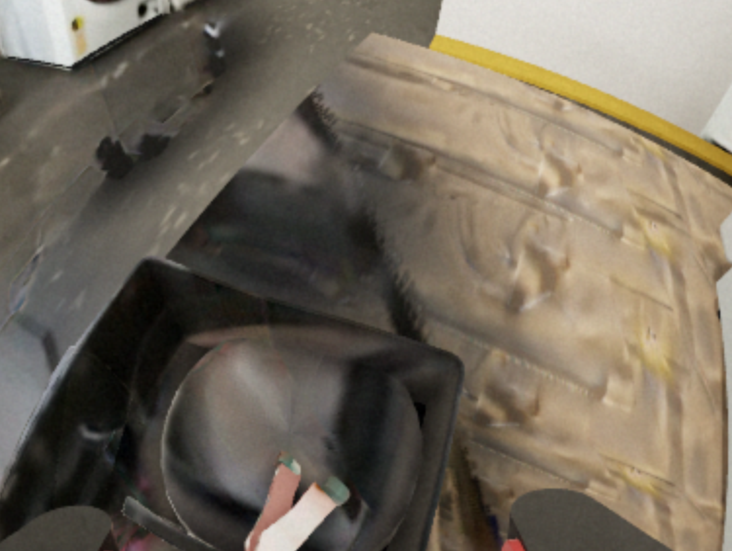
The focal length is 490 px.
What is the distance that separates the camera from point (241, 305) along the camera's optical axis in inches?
11.24

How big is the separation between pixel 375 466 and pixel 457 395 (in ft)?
0.21

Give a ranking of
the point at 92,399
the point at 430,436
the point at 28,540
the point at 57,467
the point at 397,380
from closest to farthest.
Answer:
the point at 28,540 → the point at 57,467 → the point at 92,399 → the point at 430,436 → the point at 397,380

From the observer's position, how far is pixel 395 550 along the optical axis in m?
0.26

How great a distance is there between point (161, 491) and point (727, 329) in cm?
51.5

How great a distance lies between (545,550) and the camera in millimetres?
93

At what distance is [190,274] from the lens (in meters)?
0.27

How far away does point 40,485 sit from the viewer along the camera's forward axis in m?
0.20

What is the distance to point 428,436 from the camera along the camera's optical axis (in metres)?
0.30

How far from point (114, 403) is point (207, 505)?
0.09m

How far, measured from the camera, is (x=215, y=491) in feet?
0.82

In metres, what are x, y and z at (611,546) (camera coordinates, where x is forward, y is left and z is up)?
(0.090, -0.058, -0.060)

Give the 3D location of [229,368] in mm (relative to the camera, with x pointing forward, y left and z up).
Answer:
(295, 86, -58)

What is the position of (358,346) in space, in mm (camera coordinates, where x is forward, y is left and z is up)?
(295, 5, -43)

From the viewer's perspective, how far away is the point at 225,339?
32.2 cm

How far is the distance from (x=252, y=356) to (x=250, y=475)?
78 mm

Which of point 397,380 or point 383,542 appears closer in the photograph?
point 383,542

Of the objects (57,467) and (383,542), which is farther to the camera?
(383,542)

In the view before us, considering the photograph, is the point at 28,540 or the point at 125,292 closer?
the point at 28,540

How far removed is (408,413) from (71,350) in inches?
8.18

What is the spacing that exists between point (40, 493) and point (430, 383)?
247 millimetres

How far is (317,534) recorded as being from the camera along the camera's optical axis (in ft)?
0.80

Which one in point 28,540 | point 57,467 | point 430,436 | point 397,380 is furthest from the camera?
point 397,380
